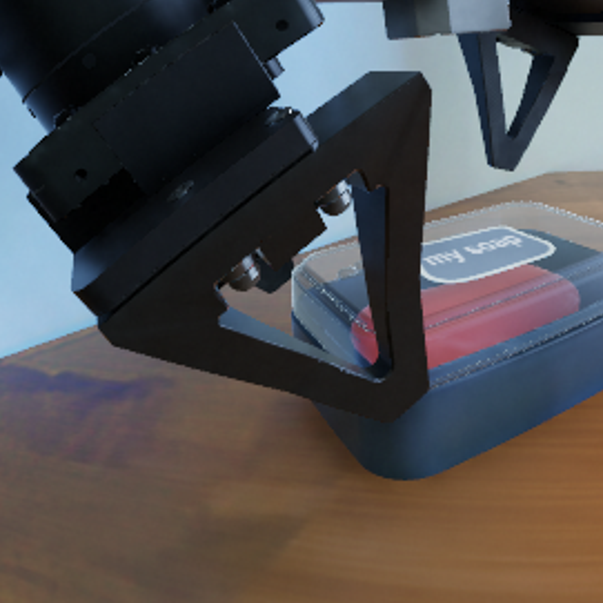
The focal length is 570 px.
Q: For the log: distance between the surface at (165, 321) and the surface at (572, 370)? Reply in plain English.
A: Best guess: 13.6 centimeters.
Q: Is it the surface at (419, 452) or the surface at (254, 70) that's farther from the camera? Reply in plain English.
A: The surface at (419, 452), I'd say.
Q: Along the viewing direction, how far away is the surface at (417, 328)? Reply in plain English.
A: It's 12.7 centimeters away.
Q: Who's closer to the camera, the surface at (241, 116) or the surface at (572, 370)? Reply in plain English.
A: The surface at (241, 116) sits closer.
